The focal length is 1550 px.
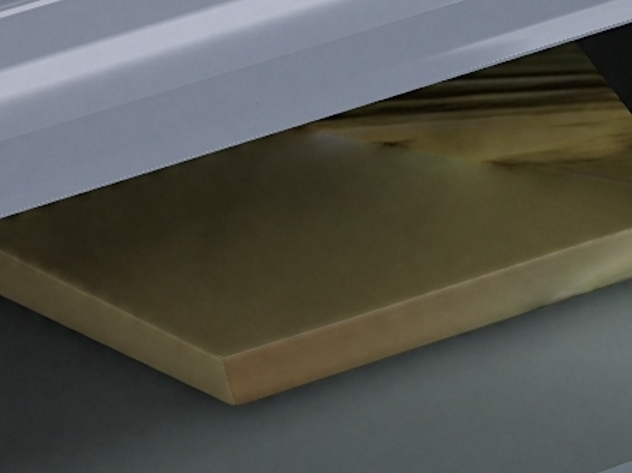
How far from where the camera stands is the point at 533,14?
382 millimetres

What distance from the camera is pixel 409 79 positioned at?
1.241ft

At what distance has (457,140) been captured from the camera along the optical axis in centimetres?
67.2

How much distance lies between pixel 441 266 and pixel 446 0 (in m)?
0.25

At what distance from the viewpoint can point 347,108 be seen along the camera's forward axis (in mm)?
376

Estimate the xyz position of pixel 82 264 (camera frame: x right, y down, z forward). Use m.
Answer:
(-0.098, 0.012, 0.651)

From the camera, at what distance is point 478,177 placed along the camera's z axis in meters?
0.65

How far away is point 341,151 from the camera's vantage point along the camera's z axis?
678mm

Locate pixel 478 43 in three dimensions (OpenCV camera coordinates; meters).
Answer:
(0.040, -0.048, 0.381)

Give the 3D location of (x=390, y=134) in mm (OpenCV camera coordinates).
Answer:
(33, -45, 681)

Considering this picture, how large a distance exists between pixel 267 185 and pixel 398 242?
7.0cm

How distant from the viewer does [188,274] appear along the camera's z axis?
2.091ft

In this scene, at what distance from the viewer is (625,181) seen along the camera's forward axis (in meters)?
0.64

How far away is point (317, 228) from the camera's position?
646mm

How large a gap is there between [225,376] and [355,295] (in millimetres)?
60
